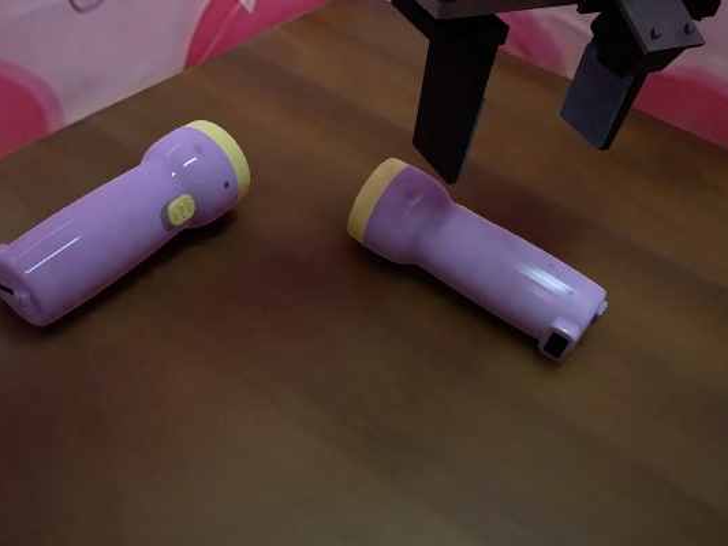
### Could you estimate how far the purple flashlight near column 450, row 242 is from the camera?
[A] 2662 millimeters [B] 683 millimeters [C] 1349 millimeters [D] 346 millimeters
[D]

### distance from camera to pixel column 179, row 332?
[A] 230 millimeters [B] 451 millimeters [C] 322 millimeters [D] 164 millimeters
[C]

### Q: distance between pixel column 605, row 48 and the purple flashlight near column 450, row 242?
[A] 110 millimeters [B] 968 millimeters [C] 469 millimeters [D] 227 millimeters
[A]

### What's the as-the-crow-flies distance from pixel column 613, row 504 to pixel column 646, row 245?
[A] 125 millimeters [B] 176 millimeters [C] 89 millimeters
[B]

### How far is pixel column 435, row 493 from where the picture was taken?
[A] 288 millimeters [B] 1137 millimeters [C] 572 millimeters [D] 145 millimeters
[A]

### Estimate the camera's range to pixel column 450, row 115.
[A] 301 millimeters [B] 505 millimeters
[A]

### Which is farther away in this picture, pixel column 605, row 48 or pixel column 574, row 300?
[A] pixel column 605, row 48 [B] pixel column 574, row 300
[B]

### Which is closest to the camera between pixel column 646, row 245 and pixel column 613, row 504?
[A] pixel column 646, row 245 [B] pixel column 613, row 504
[B]

